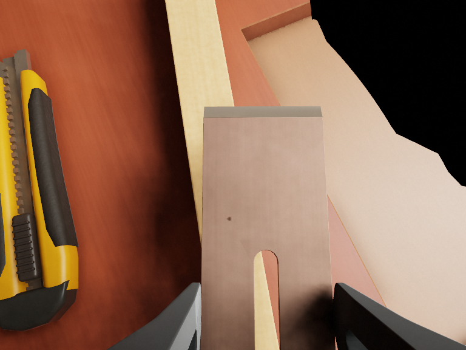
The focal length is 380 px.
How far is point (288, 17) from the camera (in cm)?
25.8
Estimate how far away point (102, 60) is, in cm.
24.0
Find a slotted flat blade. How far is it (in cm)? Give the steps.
Location: (253, 157)
Edge pixels: (202, 227), (328, 227)
Size in pixels = 328 - 202 = 126 px
Actual size: about 4.3 cm
Depth = focal length * actual size / size in pixels = 380 * 4.3 / 126 = 13.0 cm
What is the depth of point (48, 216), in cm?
19.5
